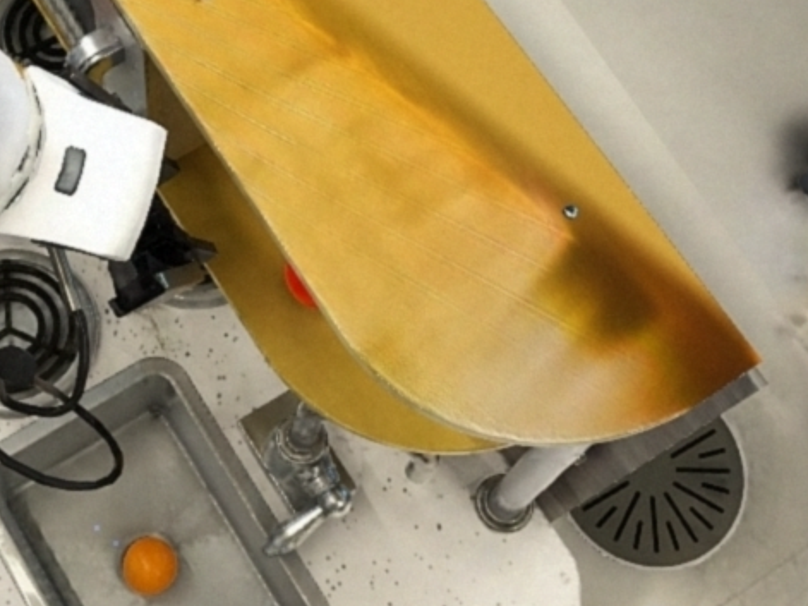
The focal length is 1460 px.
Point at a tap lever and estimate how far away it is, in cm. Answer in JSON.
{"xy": [304, 521], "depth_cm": 104.0}
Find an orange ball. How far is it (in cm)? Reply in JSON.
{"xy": [144, 575], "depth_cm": 109.2}
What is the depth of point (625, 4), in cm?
191.8
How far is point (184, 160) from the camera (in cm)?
92.0
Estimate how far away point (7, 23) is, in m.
1.210
